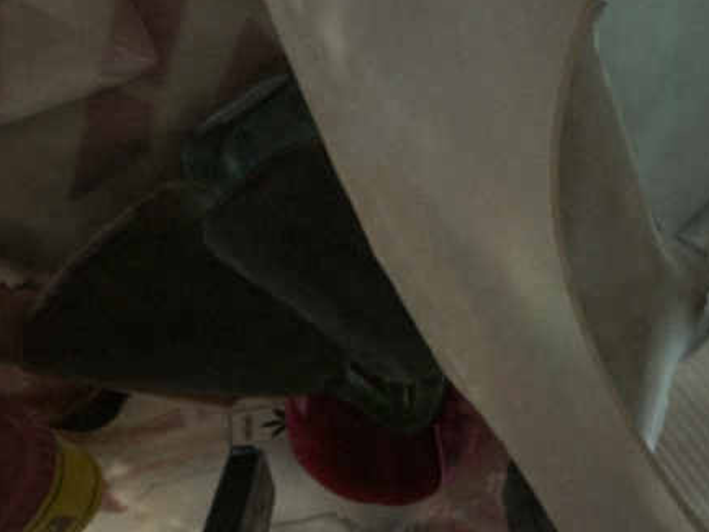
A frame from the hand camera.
What's the front-to-back distance from the surface at (585, 126) to the surface at (259, 464), relative to the camera? In millimeters, please. Just the number.
33
Tell me how far into the scene the surface at (35, 496) sits, measured from the camera. In millimeters, please. Just the number.
141
Please tell me the depth of the surface at (603, 354) as seen from the camera. In millimeters, please. Just the number.
83
